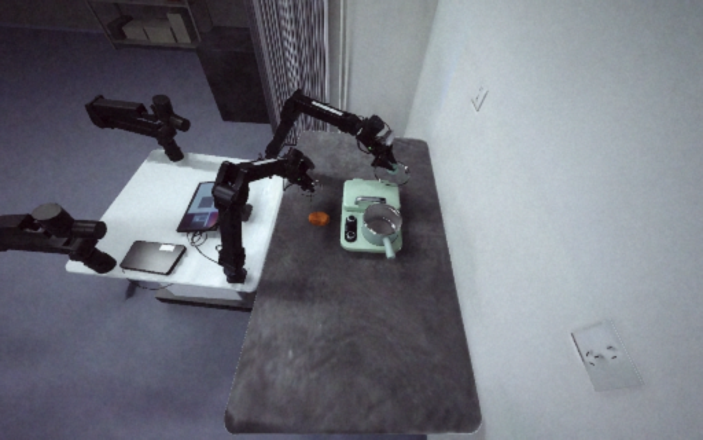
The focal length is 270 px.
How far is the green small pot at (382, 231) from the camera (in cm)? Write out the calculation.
Physical span: about 18.5 cm
Opposite edges: (376, 246), (385, 203)
Span in the image = sqrt((385 - 376)^2 + (246 - 203)^2) = 44 px
Distance from the camera = focal length * physical span / span in the image = 270 * 18.5 / 44 = 113.5 cm
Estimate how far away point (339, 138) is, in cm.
157.0
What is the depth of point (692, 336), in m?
0.350
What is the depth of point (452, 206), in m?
1.181
